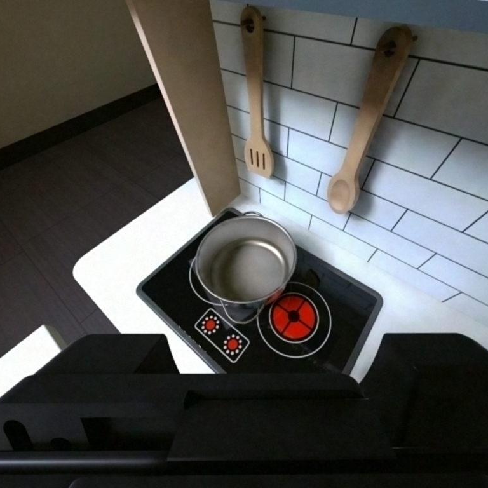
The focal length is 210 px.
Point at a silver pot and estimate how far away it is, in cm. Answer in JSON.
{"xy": [250, 258], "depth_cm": 30.9}
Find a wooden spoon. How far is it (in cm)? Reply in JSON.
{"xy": [342, 184], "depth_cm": 21.6}
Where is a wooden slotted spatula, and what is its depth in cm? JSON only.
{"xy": [262, 152], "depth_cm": 25.5}
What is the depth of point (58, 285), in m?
0.903
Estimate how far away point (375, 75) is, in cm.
14.0
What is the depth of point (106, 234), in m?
1.051
